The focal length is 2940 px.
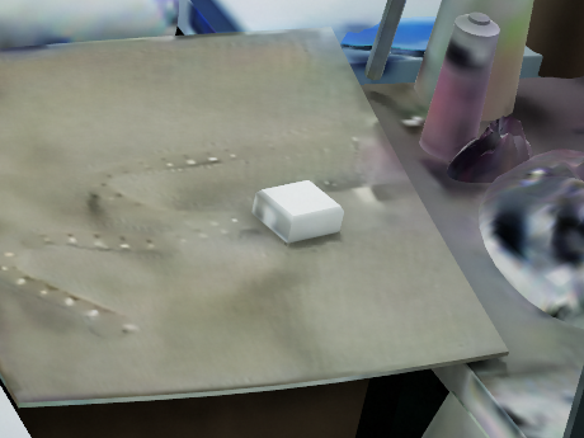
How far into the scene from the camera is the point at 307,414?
220.3 cm

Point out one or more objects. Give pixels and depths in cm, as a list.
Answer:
- beige board (111, 146): 236.9 cm
- small white block (293, 203): 230.1 cm

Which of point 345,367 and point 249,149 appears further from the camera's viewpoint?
point 249,149

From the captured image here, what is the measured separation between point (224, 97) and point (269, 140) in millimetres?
75

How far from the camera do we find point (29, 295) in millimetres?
2156

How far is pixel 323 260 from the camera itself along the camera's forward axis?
7.490 feet

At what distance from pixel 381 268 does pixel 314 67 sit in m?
0.325

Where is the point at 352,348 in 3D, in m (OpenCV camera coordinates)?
(0.045, 0.096, 2.187)

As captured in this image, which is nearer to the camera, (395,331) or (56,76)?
(395,331)

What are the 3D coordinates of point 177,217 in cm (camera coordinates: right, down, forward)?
(-9.0, -0.1, 229.2)

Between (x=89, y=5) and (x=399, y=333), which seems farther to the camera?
(x=89, y=5)

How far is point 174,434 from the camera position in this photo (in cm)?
215.8

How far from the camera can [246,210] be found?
2324mm

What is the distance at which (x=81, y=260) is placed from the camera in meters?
2.210

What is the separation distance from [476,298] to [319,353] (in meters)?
0.167

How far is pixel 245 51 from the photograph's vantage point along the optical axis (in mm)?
2566

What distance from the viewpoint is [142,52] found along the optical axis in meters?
2.529

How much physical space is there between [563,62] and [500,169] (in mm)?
230
